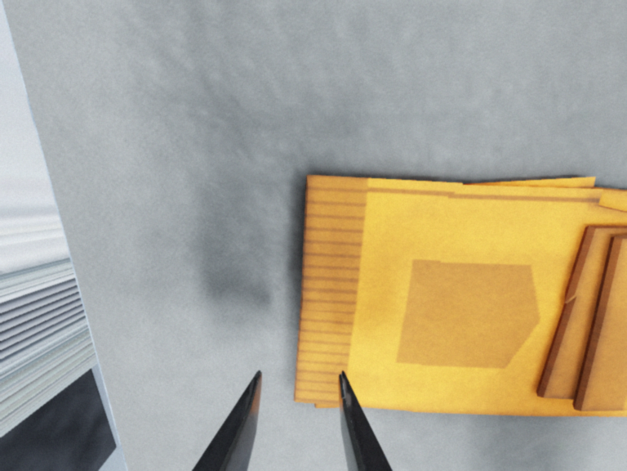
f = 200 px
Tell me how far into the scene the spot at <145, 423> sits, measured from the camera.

6 in

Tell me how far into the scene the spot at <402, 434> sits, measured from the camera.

6 in

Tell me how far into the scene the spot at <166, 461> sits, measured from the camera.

6 in

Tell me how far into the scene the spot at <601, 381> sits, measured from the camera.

4 in

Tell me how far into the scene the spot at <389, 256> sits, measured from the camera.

4 in

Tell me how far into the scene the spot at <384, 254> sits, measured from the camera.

4 in

